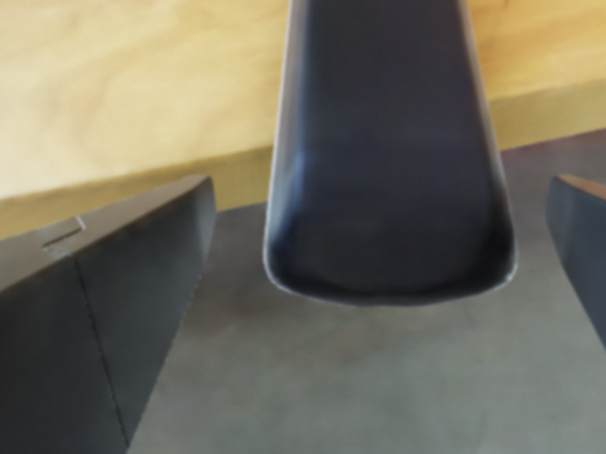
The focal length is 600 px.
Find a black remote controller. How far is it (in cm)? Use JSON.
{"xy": [380, 69], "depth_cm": 12.3}
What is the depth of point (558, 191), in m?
0.12
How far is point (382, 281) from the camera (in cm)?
10.8
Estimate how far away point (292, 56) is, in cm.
13.6
